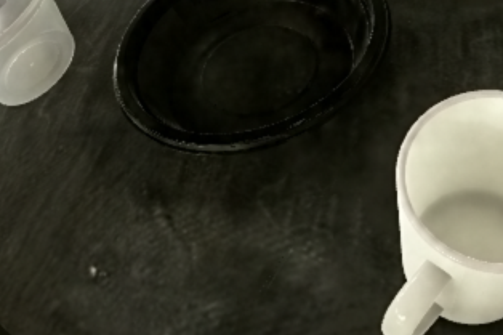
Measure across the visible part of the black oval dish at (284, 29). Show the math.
True span ~ 17.8 cm
Edge pixels: (115, 94), (387, 4)
Apparent span = sqrt((387 - 115)**2 + (94 - 4)**2) = 287 px
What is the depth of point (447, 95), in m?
0.311
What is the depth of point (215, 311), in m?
0.275
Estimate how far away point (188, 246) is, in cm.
30.0
